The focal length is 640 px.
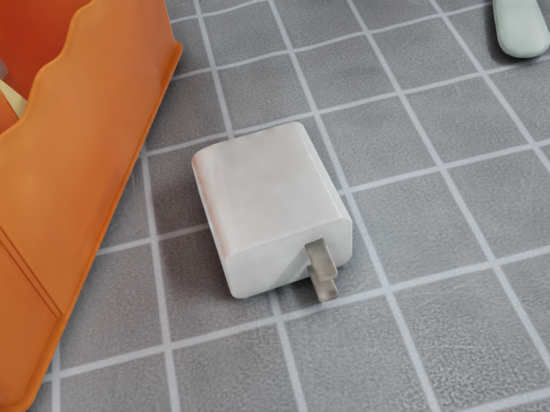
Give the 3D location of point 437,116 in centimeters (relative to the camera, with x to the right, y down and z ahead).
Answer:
(6.9, -3.8, 27.2)

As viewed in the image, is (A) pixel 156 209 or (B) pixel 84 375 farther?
(A) pixel 156 209

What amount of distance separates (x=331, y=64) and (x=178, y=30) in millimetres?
88

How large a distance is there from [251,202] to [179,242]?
0.04 m

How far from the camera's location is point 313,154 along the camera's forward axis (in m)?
0.23

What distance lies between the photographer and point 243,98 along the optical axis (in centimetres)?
29.4

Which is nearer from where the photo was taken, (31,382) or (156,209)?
(31,382)

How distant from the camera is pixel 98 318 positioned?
227 millimetres

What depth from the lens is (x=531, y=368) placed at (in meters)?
0.20

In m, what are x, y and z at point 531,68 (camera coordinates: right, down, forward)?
(0.114, -0.061, 0.283)

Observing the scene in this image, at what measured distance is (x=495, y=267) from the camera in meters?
0.22

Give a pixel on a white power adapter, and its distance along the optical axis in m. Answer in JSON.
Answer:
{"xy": [253, 175], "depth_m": 0.222}

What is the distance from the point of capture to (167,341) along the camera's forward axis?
218mm

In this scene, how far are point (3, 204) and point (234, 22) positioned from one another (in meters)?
0.19

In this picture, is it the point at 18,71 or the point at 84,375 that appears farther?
the point at 18,71

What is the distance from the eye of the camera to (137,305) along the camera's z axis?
0.749 ft

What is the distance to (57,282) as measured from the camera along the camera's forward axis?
216 mm

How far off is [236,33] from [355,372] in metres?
0.19
